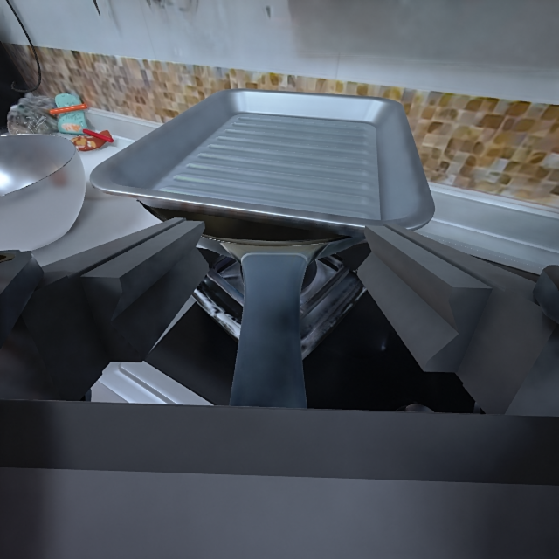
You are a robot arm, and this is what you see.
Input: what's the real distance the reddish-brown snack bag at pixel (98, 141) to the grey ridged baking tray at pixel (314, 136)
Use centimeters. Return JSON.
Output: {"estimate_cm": 74.2}
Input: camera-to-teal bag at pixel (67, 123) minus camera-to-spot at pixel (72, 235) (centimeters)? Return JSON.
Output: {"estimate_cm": 32.2}
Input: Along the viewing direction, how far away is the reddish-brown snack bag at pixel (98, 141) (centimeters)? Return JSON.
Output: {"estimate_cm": 74.2}
